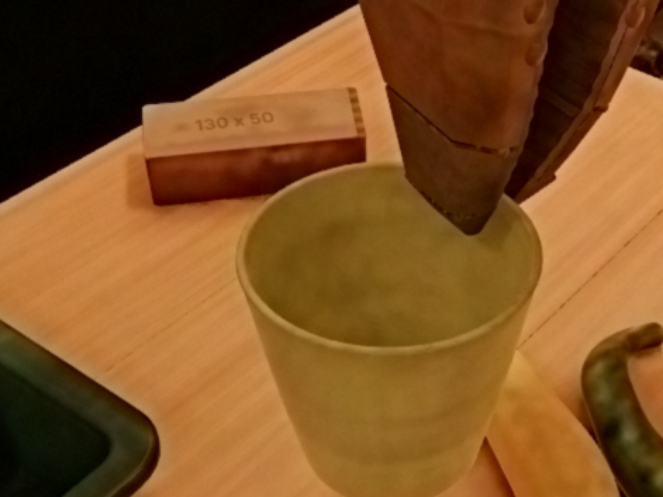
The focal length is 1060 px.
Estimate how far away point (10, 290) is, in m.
0.546
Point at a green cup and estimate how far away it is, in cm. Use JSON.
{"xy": [372, 330], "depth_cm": 34.1}
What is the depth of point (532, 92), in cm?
25.6
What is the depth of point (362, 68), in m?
0.719
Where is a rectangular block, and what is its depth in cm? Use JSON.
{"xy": [238, 133], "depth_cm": 59.6}
